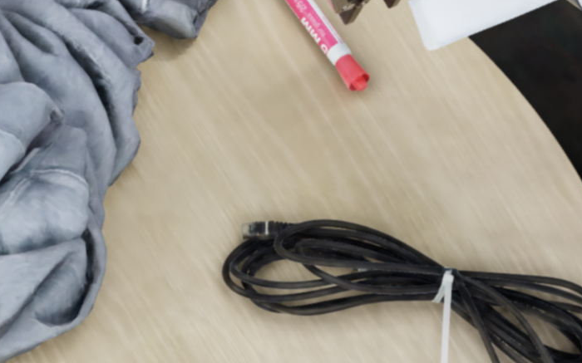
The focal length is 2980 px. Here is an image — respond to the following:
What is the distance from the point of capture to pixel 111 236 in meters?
2.146

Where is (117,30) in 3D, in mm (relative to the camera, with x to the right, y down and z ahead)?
(-127, -111, 2178)

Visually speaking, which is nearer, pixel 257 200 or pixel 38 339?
pixel 38 339

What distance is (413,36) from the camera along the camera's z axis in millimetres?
2297

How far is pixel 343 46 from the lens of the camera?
7.411ft

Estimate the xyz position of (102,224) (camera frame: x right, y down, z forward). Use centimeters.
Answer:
(-13.3, 3.1, 211.1)

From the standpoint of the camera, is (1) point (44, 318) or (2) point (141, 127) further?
(2) point (141, 127)

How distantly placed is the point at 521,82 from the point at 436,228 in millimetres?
1079

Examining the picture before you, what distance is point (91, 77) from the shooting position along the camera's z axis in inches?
85.28

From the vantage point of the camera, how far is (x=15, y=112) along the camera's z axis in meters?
2.063

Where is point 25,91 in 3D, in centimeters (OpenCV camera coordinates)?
(-18.4, -6.2, 207.0)

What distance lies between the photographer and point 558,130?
3.224 metres

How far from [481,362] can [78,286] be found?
0.970 ft

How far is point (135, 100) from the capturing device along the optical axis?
221.2 cm

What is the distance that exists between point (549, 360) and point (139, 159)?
0.337m

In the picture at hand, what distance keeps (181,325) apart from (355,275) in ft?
0.419

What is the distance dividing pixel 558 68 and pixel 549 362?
1.199 metres

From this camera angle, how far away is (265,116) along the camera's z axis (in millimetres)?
2230

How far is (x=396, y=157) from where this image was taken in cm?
222.7

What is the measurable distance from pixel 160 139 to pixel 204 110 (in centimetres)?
4.5

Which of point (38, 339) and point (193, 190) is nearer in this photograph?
point (38, 339)
